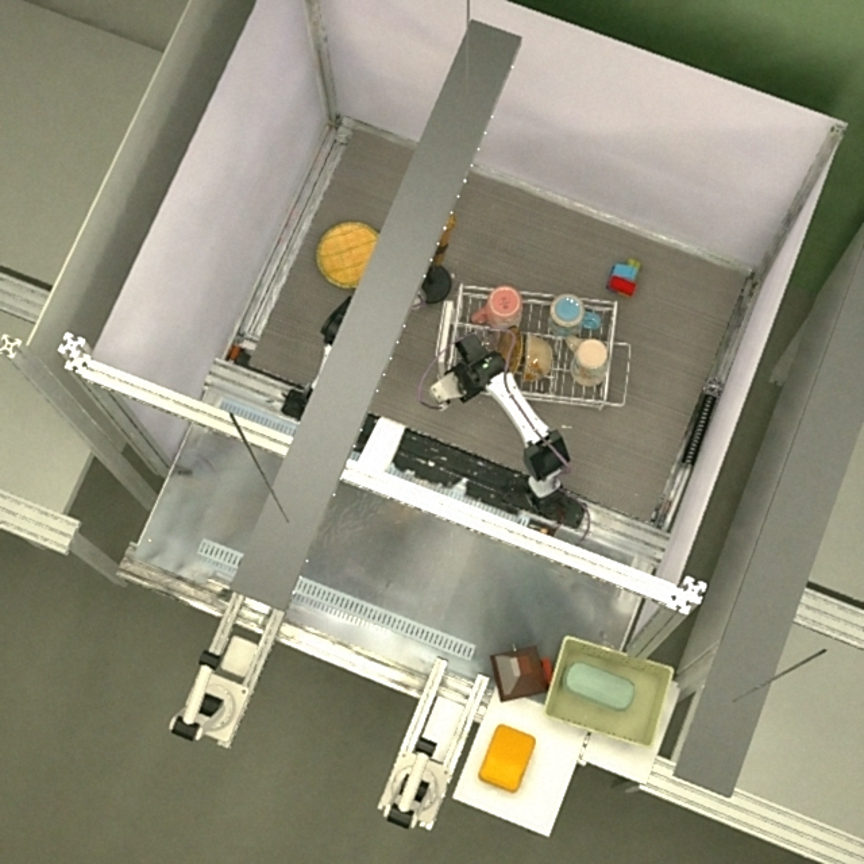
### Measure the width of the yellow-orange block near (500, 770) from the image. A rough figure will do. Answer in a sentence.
For the yellow-orange block near (500, 770), the width is 0.1 m.

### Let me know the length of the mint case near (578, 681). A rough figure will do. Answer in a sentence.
The real-world length of the mint case near (578, 681) comes to approximately 0.2 m.

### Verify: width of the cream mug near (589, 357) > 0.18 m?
No

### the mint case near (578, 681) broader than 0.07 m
Yes

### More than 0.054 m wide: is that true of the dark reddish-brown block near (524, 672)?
Yes

